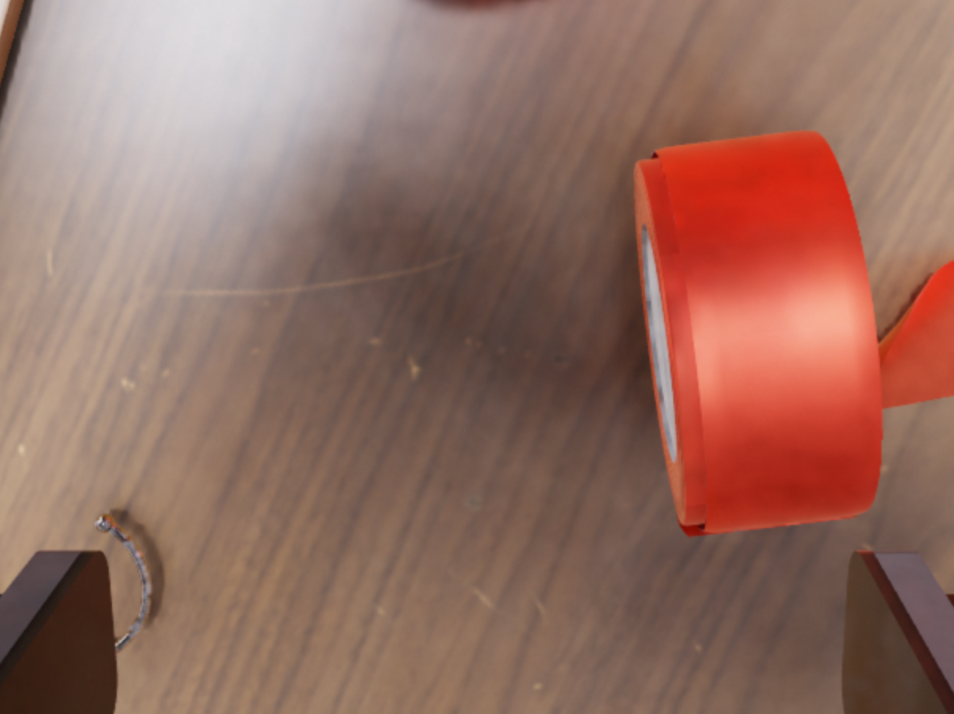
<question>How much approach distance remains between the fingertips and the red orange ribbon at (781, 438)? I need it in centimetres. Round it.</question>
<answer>10 centimetres along the approach axis.</answer>
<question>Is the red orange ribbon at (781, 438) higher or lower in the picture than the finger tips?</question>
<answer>The red orange ribbon at (781, 438) is higher in the picture.</answer>
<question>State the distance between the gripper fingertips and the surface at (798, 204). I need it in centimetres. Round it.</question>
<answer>Distance is 13 centimetres.</answer>
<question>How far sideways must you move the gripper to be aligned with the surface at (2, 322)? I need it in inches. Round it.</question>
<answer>Should be 5 inches to the left.</answer>
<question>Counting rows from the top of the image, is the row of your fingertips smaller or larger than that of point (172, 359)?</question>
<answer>The row number is larger for the fingertips.</answer>
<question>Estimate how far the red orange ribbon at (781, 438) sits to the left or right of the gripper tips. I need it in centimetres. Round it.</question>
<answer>I'd say 6 centimetres to the right.</answer>
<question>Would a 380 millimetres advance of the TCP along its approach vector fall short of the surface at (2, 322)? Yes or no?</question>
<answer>no</answer>
